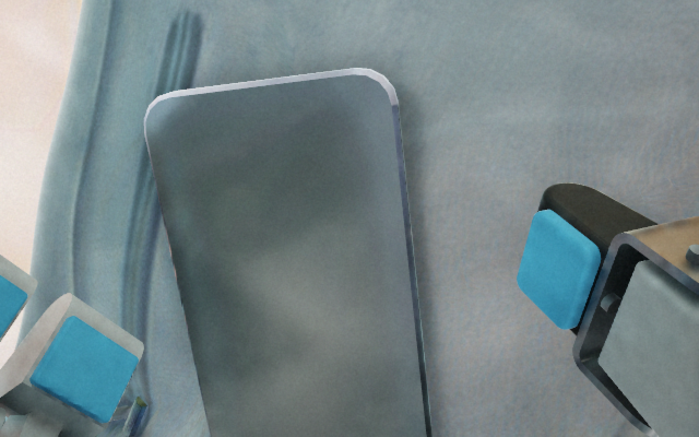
pixel (152, 209) depth from viewpoint = 201 mm
sensor-to-pixel (630, 82) distance = 173 mm
lens-to-pixel (61, 231) distance = 234 mm
